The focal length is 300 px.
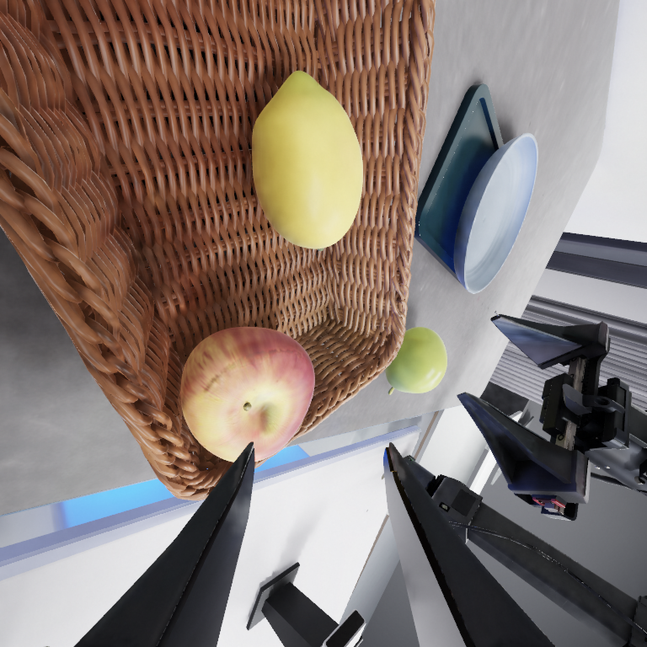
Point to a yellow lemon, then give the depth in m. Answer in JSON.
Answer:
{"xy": [317, 152], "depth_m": 0.131}

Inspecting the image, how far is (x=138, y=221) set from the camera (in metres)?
0.142

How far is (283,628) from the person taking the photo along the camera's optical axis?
34.9 centimetres

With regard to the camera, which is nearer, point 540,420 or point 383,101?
point 383,101

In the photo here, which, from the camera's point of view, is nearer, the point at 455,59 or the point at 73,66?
the point at 73,66

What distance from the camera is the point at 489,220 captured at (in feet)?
1.408

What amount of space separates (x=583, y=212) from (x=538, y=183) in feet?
2.872

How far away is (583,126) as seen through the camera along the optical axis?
0.622m

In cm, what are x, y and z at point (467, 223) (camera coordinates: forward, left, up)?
(34.0, -16.3, 11.3)

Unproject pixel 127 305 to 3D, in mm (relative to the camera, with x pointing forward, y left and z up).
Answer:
(128, 83, 8)

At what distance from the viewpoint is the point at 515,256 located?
63.1cm

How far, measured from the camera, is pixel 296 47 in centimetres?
16.0

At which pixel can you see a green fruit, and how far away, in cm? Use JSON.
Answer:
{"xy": [415, 360], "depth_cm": 33.8}

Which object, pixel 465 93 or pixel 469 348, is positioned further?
pixel 469 348

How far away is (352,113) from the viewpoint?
18.2 centimetres

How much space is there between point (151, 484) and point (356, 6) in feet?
1.798

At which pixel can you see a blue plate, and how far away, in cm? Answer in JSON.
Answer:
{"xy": [490, 200], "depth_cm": 40.4}

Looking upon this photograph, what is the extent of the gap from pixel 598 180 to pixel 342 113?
4.071 ft

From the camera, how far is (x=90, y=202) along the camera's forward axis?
108 millimetres

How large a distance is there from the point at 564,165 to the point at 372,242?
68.3 cm
